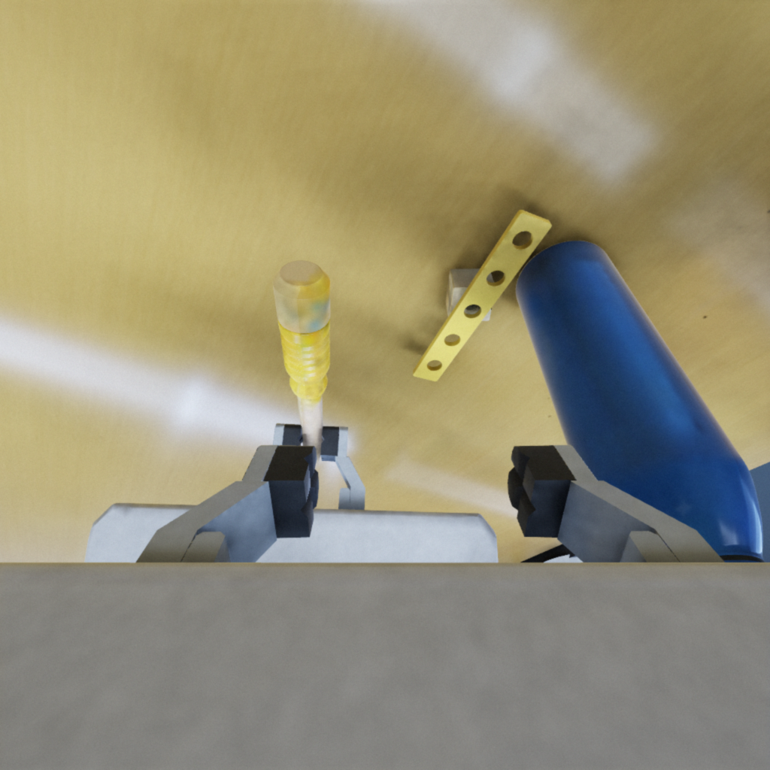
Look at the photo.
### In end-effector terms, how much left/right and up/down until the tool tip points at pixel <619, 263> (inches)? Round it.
6 inches right; 1 inch up

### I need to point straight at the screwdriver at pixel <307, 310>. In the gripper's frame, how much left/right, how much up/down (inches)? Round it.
1 inch left / 1 inch up

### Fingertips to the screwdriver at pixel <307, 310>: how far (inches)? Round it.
Roughly 3 inches

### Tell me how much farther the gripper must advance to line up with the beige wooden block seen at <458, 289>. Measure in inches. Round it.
Roughly 8 inches

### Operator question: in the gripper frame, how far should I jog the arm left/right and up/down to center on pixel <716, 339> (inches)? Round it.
11 inches right, then 2 inches down

